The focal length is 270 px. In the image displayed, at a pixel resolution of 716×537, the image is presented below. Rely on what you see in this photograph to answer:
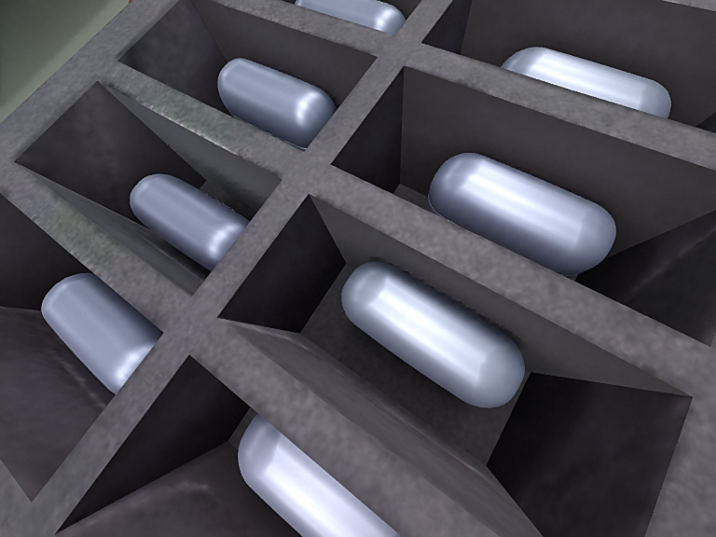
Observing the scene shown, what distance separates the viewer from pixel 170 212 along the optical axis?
96mm

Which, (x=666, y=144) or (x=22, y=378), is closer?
(x=666, y=144)

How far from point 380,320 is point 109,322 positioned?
8.7 cm

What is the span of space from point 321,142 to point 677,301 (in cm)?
9.7

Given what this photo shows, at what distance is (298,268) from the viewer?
0.300 ft

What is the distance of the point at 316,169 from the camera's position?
7.6 centimetres

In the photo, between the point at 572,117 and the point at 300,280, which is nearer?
the point at 572,117

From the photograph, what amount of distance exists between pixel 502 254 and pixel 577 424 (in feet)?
0.169

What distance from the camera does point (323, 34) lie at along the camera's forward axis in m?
0.092

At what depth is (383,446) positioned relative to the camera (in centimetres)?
5.5

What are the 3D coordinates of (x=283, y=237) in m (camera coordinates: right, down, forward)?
(-0.020, -0.008, 0.074)

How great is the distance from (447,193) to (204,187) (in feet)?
0.446

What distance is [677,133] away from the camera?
66 millimetres

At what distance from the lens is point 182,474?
0.088 metres

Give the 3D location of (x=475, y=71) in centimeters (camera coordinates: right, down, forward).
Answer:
(3.4, -5.7, 7.9)

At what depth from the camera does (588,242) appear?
0.078 metres
